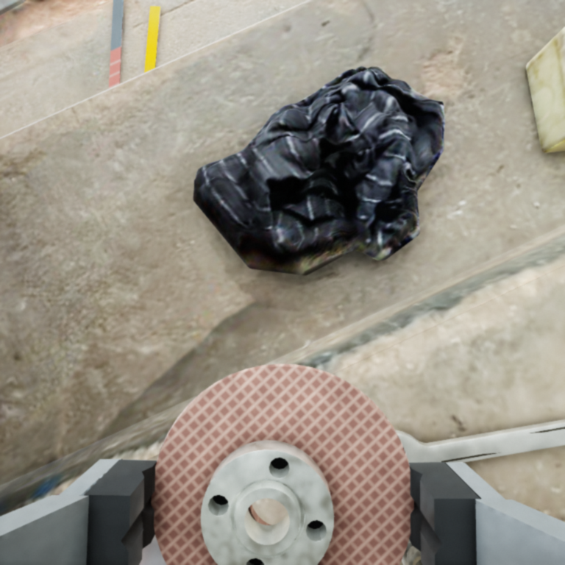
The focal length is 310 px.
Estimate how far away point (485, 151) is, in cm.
24.0
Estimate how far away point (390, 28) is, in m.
0.25
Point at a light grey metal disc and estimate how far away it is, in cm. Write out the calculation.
Position in the image: (307, 502)
Opposite edges: (202, 502), (332, 502)
Size in pixels = 332 - 202 = 130 px
True size: about 2.9 cm
Distance = focal length * true size / size in pixels = 310 * 2.9 / 130 = 6.9 cm
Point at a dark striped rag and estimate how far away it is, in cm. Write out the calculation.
Position in the image: (341, 146)
Opposite edges: (237, 254), (442, 103)
Size in pixels = sqrt((442 - 237)^2 + (254 - 103)^2) = 255 px
True size: about 15.9 cm
Distance = focal length * true size / size in pixels = 310 * 15.9 / 255 = 19.3 cm
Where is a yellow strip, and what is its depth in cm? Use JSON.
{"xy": [151, 40], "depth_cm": 40.1}
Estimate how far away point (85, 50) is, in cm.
40.5
